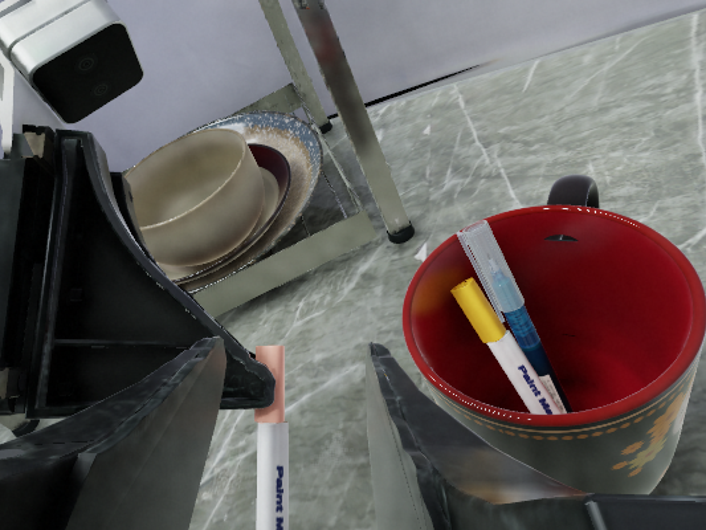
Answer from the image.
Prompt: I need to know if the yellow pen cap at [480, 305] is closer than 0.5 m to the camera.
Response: Yes

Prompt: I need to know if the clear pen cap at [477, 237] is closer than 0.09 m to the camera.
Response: No

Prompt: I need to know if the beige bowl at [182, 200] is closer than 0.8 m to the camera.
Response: Yes

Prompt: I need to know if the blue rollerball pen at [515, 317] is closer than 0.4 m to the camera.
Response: Yes

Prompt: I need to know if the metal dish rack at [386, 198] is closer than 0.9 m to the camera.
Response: Yes

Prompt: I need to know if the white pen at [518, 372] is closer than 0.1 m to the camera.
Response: No

